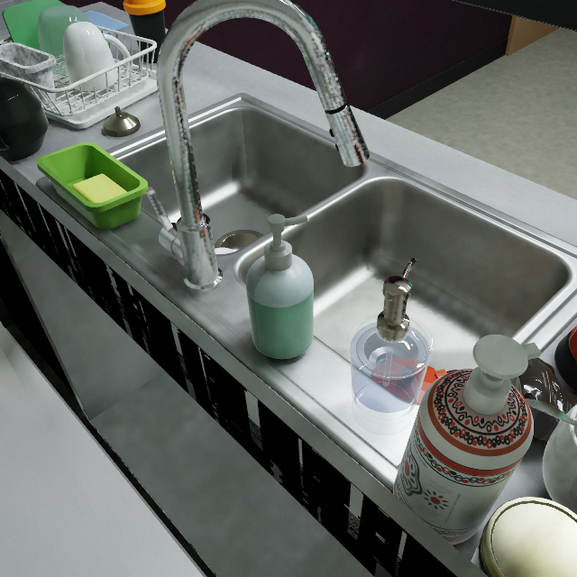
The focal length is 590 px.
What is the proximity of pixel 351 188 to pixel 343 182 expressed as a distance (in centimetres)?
12.7

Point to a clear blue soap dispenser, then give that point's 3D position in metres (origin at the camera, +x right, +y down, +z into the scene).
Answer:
(374,348), at (0.082, 0.057, 0.562)

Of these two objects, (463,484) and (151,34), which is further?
(151,34)

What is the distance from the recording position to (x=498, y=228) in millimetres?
898

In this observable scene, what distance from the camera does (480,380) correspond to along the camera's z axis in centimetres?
42.5

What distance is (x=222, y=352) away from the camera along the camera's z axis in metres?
0.61

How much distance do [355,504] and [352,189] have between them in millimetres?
567

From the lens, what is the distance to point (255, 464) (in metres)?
1.49

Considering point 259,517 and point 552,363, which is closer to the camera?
point 552,363

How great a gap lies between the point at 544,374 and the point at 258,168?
83.3 cm

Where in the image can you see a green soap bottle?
(289, 288)

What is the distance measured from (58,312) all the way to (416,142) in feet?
2.88

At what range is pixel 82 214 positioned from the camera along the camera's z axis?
94.6 cm

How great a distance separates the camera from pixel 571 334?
0.69 m

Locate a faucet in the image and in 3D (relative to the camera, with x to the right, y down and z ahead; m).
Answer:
[199,243], at (-0.116, -0.058, 0.764)

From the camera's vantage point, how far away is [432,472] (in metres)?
0.47

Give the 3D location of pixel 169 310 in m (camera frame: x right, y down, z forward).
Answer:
(-0.132, 0.025, 0.655)

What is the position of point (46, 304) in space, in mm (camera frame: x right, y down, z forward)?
(-545, 36, 1323)

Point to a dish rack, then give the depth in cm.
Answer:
(96, 102), 120.7 cm

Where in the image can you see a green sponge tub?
(128, 205)

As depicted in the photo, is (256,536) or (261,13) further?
(256,536)

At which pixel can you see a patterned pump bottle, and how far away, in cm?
(443, 457), 44.5 cm

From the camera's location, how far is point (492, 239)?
91.4 cm
